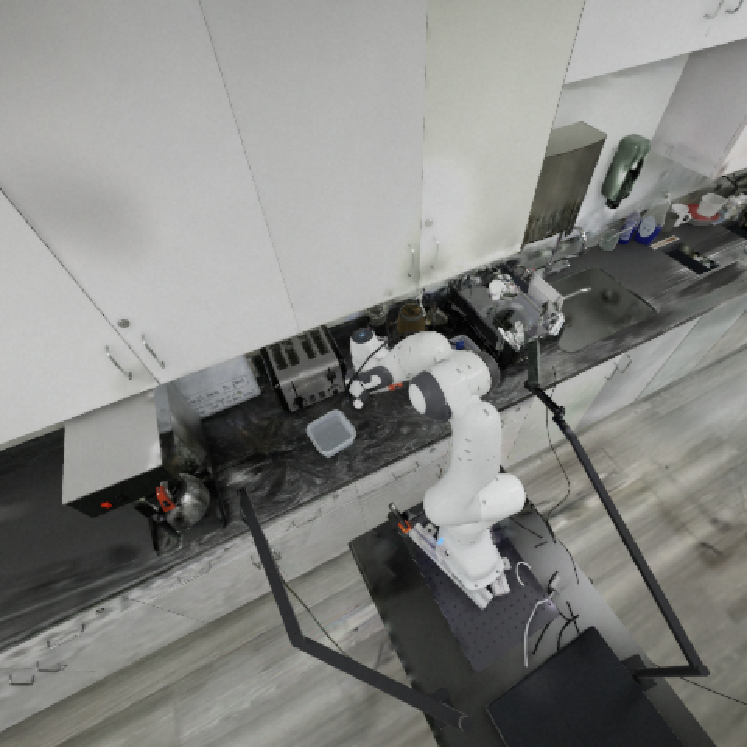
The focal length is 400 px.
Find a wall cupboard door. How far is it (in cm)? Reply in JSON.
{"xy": [294, 109], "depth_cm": 77.8}
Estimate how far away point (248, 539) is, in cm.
138.0
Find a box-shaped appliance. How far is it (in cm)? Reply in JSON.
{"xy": [98, 455], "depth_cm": 98.8}
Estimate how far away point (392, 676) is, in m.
1.753
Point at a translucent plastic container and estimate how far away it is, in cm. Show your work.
Position in the image: (336, 427)
Endpoints: (314, 444), (348, 421)
Apparent span = sqrt((348 - 314)^2 + (444 - 421)^2) = 41 px
Actual span: about 14.8 cm
Depth = focal length * actual span / apparent span = 400 * 14.8 / 41 = 144.4 cm
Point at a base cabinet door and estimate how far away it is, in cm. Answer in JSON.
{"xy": [159, 631], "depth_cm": 161.1}
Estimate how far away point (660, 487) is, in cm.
220.6
